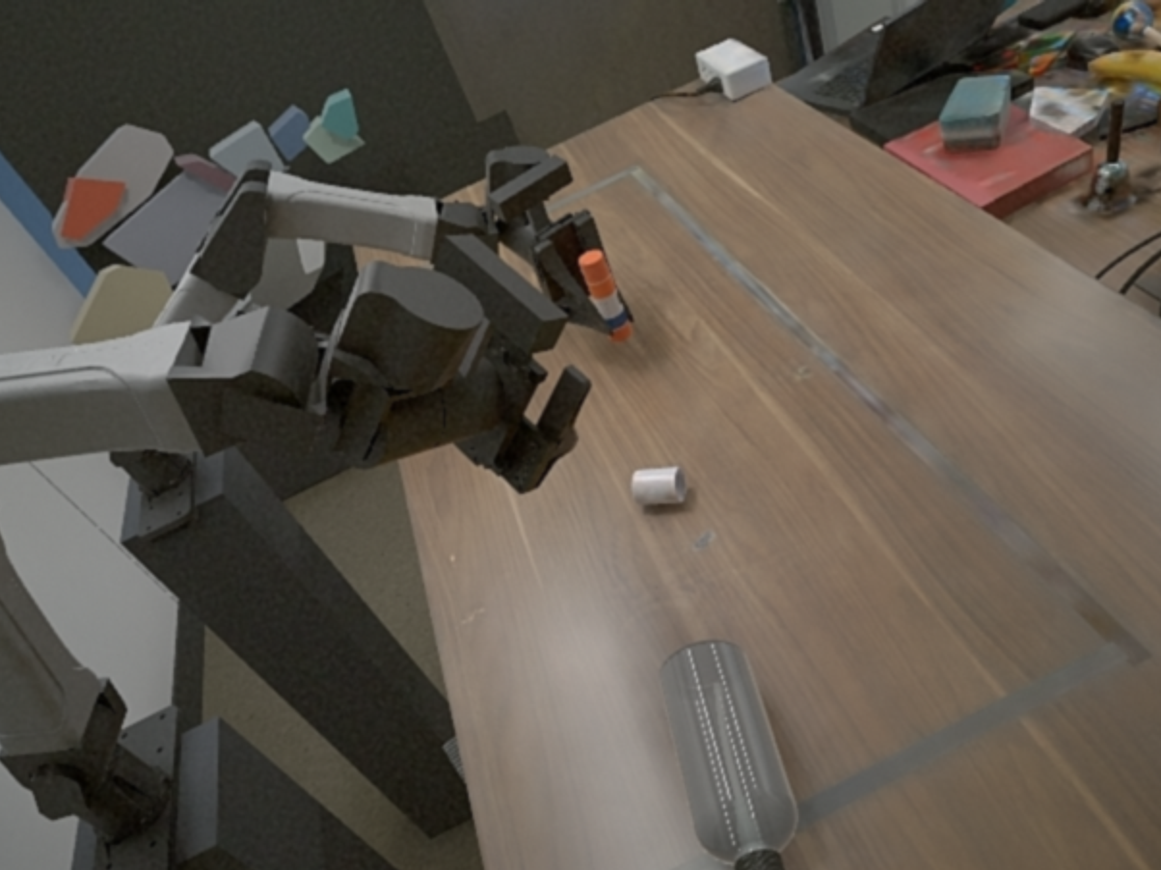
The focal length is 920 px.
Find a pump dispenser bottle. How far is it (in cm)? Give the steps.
Pixel: (716, 689)
Edge pixels: (684, 798), (784, 773)
Apparent size = sqrt((784 - 684)^2 + (798 - 773)^2) = 103 px
Physical size: about 6.8 cm
Depth = focal length * physical size / apparent size = 920 * 6.8 / 103 = 60.7 cm
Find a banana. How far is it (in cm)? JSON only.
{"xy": [1127, 60], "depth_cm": 128.0}
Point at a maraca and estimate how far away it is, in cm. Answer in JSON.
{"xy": [1127, 24], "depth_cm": 133.2}
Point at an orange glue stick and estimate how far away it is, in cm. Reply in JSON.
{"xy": [610, 296], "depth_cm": 99.2}
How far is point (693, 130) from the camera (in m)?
1.462
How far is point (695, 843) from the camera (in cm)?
64.6
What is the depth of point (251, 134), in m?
2.201
